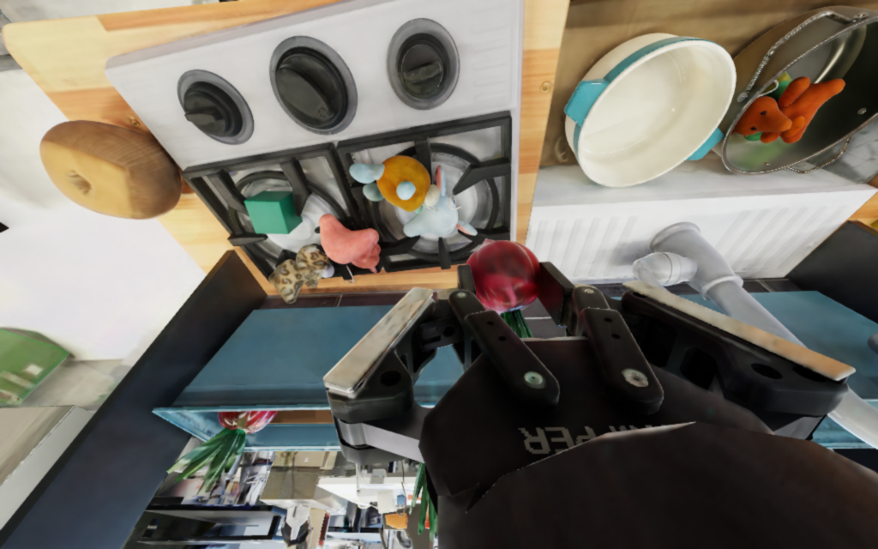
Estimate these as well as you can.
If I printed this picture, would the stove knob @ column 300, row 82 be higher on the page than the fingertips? Yes.
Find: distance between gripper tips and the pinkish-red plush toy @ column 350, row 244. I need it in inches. I'd put it at 5.1in.
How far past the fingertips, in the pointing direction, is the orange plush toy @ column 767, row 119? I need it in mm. About 144mm, forward only.
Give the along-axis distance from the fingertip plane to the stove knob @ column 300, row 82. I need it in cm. 6.0cm from the fingertips.
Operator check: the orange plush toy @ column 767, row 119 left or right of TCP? Looks like right.
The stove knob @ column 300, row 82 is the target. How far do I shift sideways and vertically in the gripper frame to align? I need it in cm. Move 13.0cm to the left and 11.0cm up.
